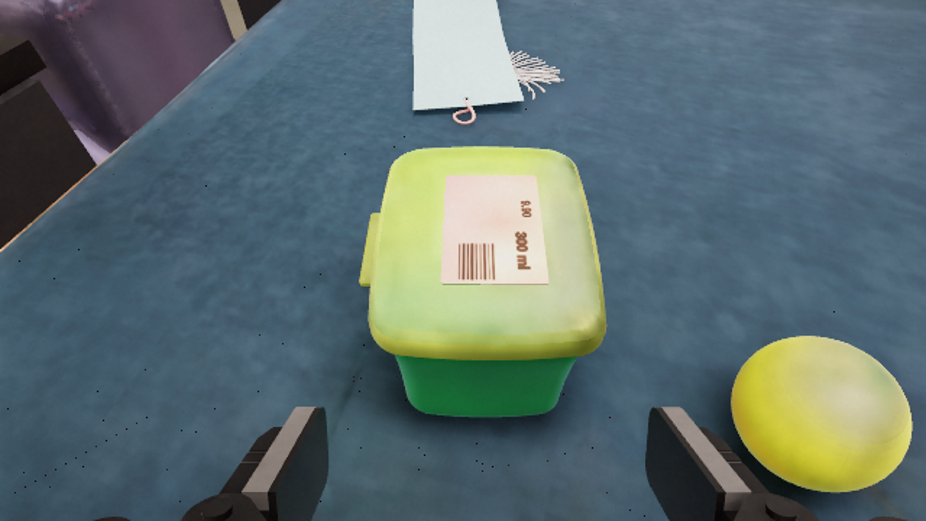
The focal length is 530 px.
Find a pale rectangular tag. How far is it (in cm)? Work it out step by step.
Position in the image: (456, 51)
Edge pixels: (413, 62), (539, 62)
Apparent span = 539 - 413 = 126 px
Real span ≈ 8.9 cm
Depth = focal length * real span / apparent span = 530 * 8.9 / 126 = 37.4 cm
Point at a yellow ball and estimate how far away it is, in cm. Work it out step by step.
Position in the image: (818, 427)
Edge pixels: (787, 481), (854, 347)
Apparent span = sqrt((854 - 787)^2 + (481 - 347)^2) = 150 px
Real span ≈ 4.8 cm
Depth = focal length * real span / apparent span = 530 * 4.8 / 150 = 17.0 cm
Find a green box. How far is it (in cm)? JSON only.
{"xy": [465, 333], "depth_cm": 14.9}
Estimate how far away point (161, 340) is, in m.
0.228
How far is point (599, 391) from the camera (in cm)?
21.1
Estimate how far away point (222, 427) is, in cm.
20.2
